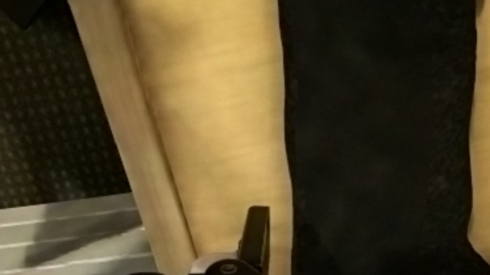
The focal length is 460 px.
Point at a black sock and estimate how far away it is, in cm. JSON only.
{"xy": [382, 175], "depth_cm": 17.5}
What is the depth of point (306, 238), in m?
0.20
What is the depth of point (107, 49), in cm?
18.4
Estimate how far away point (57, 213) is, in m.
0.76
